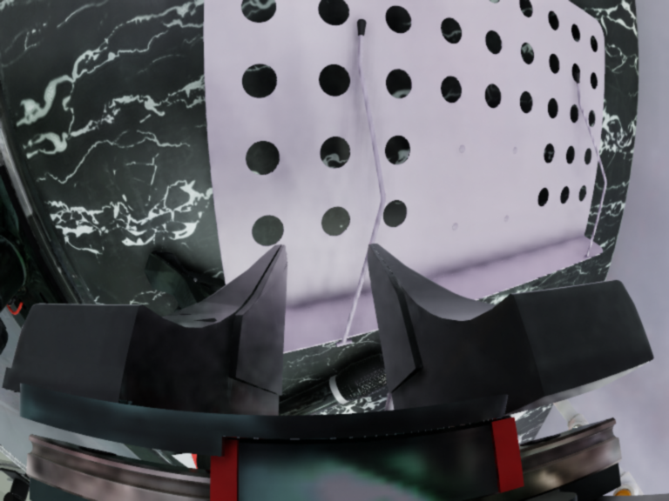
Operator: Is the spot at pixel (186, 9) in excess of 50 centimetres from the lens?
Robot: no
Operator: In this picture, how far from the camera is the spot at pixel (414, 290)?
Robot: 9.2 centimetres
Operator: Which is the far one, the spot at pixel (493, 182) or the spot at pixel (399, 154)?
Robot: the spot at pixel (399, 154)
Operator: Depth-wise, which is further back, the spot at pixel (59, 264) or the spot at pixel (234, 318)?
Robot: the spot at pixel (59, 264)
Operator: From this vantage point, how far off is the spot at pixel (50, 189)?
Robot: 24.3 centimetres
